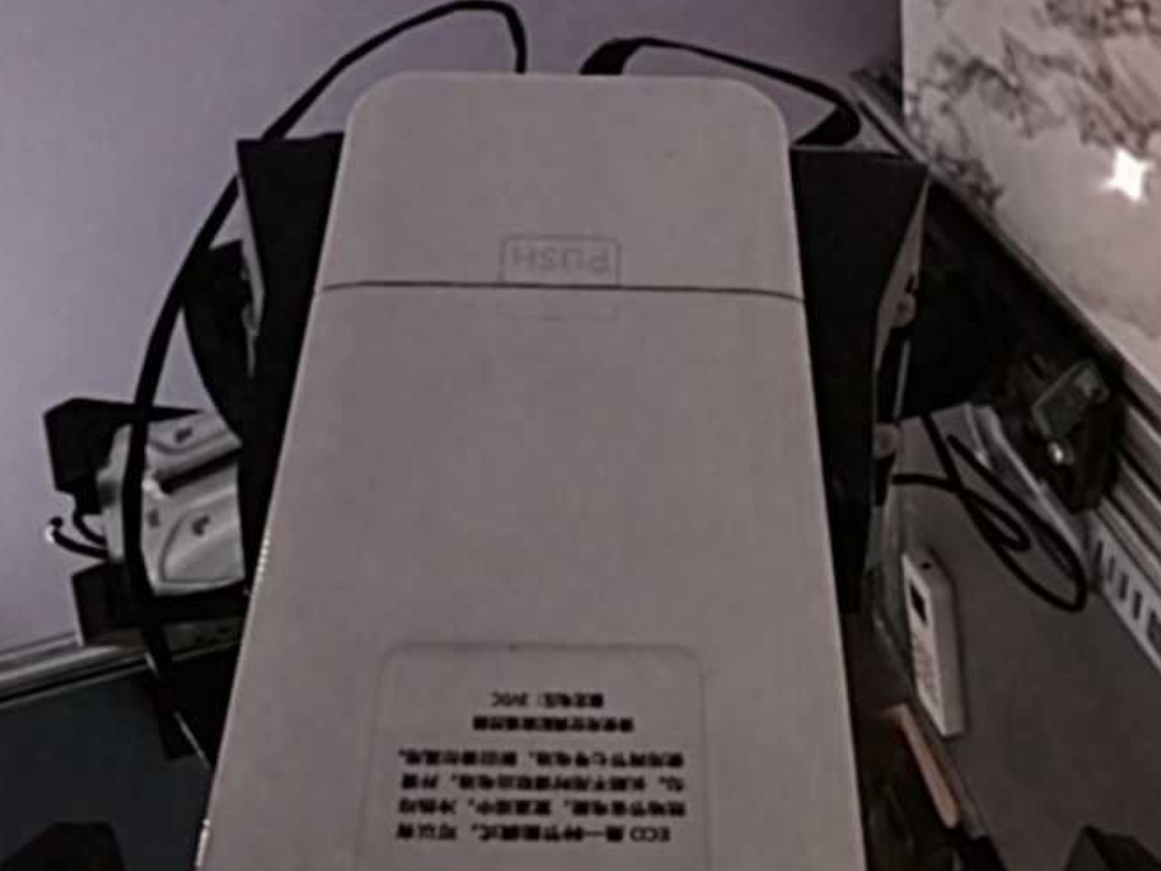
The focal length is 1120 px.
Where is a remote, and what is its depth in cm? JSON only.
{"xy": [929, 592], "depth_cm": 74.8}
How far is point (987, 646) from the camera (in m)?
0.710
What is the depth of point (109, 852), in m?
0.094
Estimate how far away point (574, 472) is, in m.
0.110
